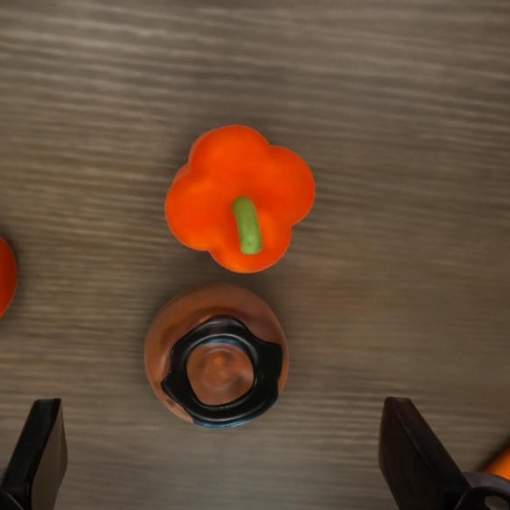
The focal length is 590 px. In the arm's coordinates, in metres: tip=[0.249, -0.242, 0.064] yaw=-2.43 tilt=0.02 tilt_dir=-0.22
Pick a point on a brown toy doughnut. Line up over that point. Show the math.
Brown toy doughnut: pixel (237, 355)
Going straight down, the gripper lands at: (211, 314)
Offset right in the image ≈ 0.011 m
Offset up in the image ≈ -0.019 m
Image right, in the arm's axes = (cos(yaw), sin(yaw)) = (cos(-2.43), sin(-2.43)) = (-0.757, -0.653)
Image up, in the arm's axes = (-sin(yaw), cos(yaw)) = (0.653, -0.757)
Move = offset right × image right + offset up × image up = 0.011 × (-0.757, -0.653) + (-0.019) × (0.653, -0.757) = (-0.021, 0.007) m
Target = tip + move = (0.249, -0.242) + (-0.021, 0.007) = (0.228, -0.235) m
Length of the move = √((-0.021)² + 0.007²) = 0.022 m
Lined up before the move (within 0.02 m)? 0.022 ≥ 0.02, so no
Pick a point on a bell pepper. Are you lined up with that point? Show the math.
Bell pepper: pixel (227, 186)
Going straight down, the gripper lands at: (211, 314)
Offset right in the image ≈ 0.004 m
Offset up in the image ≈ 0.058 m
Image right, in the arm's axes = (cos(yaw), sin(yaw)) = (cos(-2.43), sin(-2.43)) = (-0.757, -0.653)
Image up, in the arm's axes = (-sin(yaw), cos(yaw)) = (0.653, -0.757)
Move = offset right × image right + offset up × image up = 0.004 × (-0.757, -0.653) + 0.058 × (0.653, -0.757) = (0.035, -0.047) m
Target = tip + move = (0.249, -0.242) + (0.035, -0.047) = (0.284, -0.289) m
Length of the move = √(0.035² + (-0.047)²) = 0.059 m
Lined up (within 0.02 m)? 0.059 ≥ 0.02, so no
